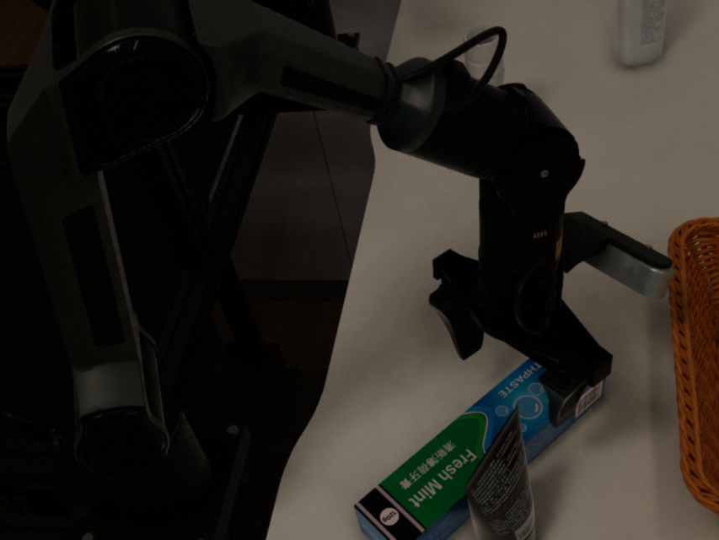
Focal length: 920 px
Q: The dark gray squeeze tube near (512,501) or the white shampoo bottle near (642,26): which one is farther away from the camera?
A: white shampoo bottle
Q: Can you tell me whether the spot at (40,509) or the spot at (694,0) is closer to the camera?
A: spot at (40,509)
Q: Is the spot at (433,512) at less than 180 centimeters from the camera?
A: Yes.
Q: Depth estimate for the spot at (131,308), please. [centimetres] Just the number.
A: 61.5
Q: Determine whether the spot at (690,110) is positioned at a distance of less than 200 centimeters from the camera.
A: Yes.
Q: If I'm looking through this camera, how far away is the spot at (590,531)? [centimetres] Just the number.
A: 72.4
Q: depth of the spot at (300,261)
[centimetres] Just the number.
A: 191.2
